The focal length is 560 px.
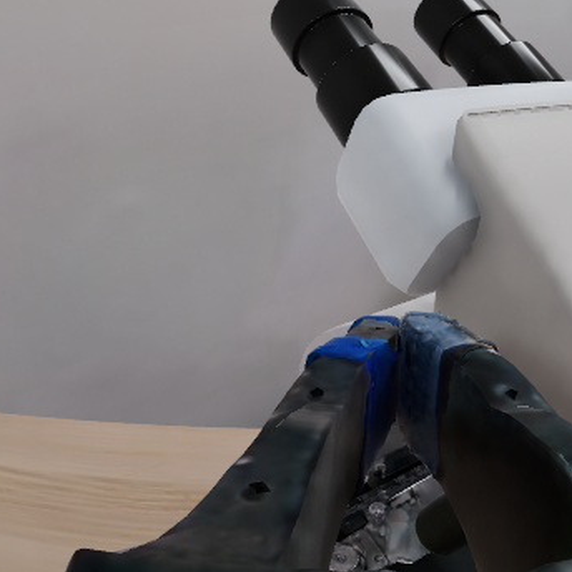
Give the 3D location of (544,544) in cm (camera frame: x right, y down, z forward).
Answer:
(3.0, 3.1, 5.7)

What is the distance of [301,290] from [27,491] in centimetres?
87.8

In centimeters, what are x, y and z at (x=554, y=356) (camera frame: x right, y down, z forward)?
(5.7, 1.5, 11.0)

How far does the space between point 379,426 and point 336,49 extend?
11.2 centimetres

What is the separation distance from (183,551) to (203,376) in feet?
3.908

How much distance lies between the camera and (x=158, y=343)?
1102 mm

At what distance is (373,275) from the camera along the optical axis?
140.7 centimetres

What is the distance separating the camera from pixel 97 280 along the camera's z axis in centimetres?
96.5

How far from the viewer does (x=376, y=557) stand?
0.675 ft

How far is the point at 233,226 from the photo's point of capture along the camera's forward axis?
3.592 feet

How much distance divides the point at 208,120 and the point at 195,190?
130 millimetres

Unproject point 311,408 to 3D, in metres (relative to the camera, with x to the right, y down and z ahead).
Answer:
(0.003, 0.017, 0.075)

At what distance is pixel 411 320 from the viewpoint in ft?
0.327

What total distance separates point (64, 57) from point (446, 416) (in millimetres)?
856

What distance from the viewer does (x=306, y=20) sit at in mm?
162

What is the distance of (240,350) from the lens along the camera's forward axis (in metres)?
1.242

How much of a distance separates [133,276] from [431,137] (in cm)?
93.5

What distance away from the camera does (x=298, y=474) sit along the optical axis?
5.6 cm
